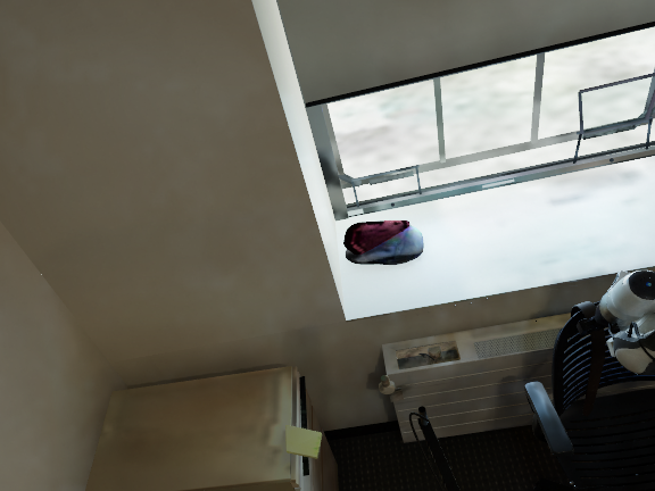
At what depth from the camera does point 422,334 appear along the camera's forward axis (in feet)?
6.49

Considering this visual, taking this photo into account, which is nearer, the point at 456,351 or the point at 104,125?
the point at 104,125

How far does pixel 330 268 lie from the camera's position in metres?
1.75

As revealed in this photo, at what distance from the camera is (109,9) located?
119.9cm

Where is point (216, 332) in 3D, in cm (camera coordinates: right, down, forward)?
(-35.9, 28.1, 191.1)

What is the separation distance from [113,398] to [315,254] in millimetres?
844

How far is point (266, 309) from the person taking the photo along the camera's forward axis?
1.85m

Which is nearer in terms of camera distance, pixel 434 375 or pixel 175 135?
pixel 175 135

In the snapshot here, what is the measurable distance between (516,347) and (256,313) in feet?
2.69

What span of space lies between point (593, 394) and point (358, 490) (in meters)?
0.93

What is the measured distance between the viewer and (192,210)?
5.141 feet

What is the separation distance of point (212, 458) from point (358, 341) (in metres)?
0.60

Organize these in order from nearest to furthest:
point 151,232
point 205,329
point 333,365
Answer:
1. point 151,232
2. point 205,329
3. point 333,365

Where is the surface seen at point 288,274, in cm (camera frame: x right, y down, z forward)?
(-11.6, 8.5, 175.1)

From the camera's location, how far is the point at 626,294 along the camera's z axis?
4.256 ft

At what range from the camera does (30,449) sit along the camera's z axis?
4.895 ft

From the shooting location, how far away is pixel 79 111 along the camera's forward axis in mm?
1349

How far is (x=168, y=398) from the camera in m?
1.87

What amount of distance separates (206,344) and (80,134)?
83.8 cm

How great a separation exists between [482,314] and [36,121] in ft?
4.58

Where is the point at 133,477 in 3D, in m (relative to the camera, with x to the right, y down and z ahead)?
(-0.559, 0.670, 1.689)

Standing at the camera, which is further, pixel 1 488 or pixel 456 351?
pixel 456 351

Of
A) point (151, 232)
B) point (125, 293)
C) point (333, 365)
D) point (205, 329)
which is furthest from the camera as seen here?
point (333, 365)
